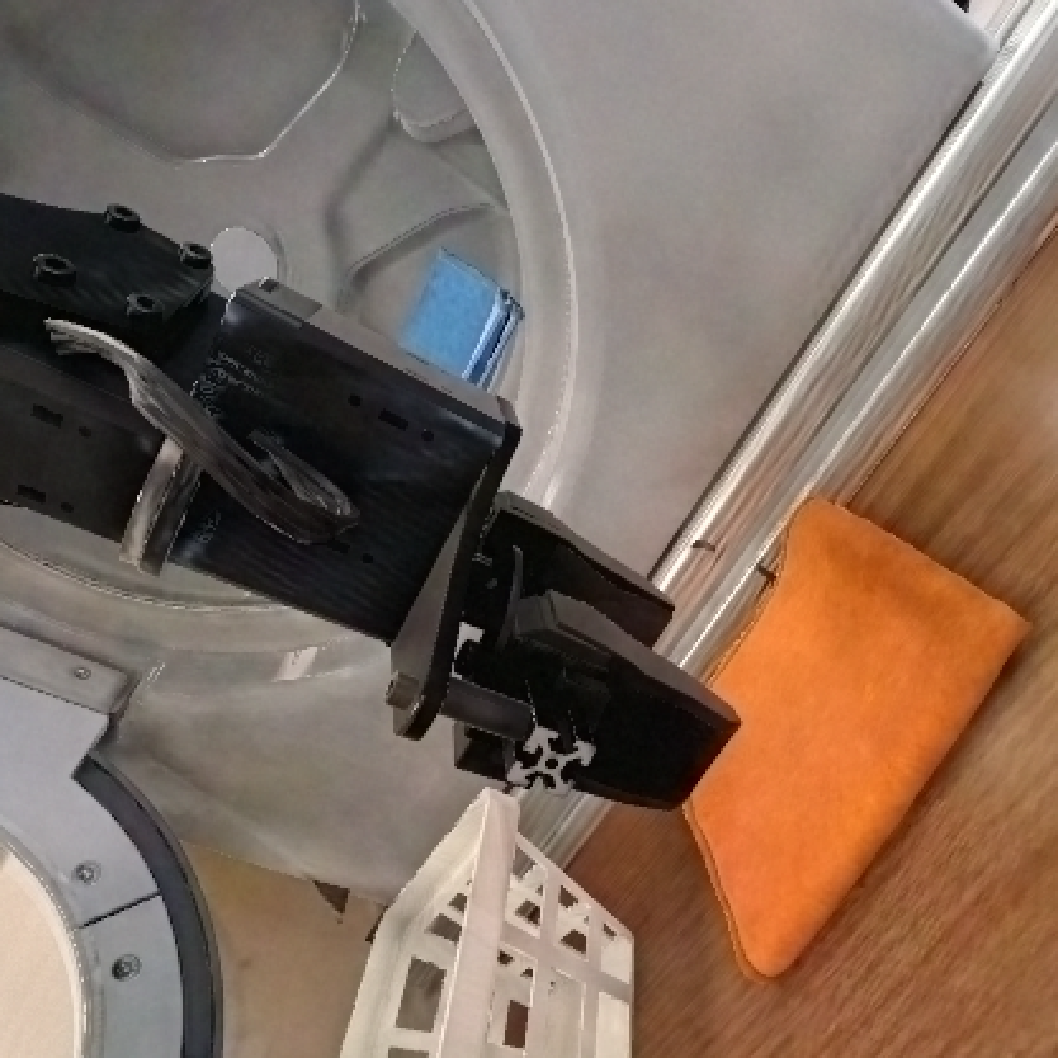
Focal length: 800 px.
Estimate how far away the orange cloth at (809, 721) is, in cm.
21.4
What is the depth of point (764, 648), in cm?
25.0
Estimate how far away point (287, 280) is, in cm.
32.1
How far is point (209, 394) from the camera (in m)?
0.12
